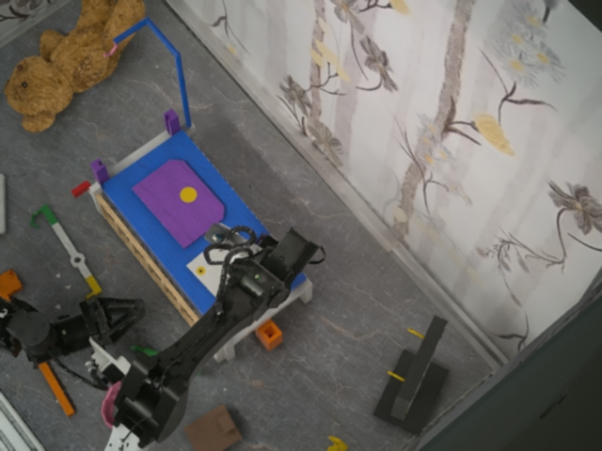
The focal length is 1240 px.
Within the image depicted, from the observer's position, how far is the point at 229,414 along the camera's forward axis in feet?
7.174

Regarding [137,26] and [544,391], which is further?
[137,26]

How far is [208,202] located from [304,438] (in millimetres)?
451

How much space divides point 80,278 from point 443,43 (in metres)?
0.891

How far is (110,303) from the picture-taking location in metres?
2.116

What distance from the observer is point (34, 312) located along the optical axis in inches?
80.27

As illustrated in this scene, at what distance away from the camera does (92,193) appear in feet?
7.308

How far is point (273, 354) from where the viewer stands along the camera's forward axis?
2228mm

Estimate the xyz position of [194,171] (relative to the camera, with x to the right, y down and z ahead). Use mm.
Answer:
(-194, -98, 2250)

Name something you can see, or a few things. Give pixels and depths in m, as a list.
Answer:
- bed [110,194]: 2.231 m
- brown board [213,436]: 2.158 m
- headboard [181,205]: 2.219 m
- viewer [415,404]: 2.181 m

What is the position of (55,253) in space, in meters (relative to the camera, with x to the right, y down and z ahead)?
(-0.454, 0.051, 2.296)

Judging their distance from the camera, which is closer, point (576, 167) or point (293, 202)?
point (576, 167)

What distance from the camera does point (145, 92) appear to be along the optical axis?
242.2 cm

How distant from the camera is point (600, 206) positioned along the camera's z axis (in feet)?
5.383

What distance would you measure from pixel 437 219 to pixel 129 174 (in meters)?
0.562

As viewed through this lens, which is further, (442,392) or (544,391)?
(442,392)

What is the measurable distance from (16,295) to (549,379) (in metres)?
1.049

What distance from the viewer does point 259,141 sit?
2.385 metres
